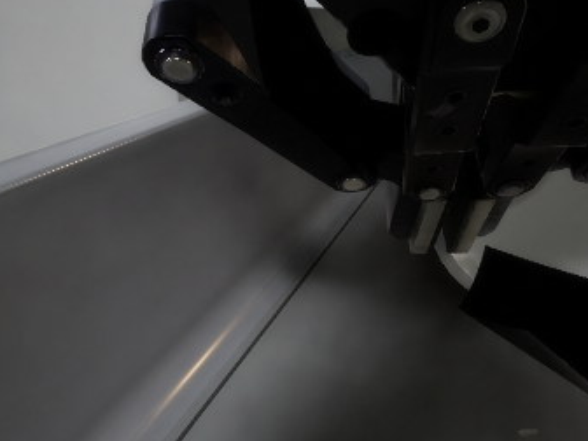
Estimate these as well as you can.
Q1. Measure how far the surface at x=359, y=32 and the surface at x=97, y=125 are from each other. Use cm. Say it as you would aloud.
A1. eighteen centimetres

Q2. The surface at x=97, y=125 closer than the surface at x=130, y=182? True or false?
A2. false

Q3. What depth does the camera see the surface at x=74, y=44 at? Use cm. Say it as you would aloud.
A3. twenty-two centimetres

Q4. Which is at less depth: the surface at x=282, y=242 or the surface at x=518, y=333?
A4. the surface at x=518, y=333

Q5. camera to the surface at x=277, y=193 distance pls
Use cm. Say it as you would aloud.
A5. twenty centimetres

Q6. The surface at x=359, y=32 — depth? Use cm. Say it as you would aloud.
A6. eight centimetres

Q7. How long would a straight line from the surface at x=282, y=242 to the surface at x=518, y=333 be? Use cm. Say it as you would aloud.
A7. nineteen centimetres

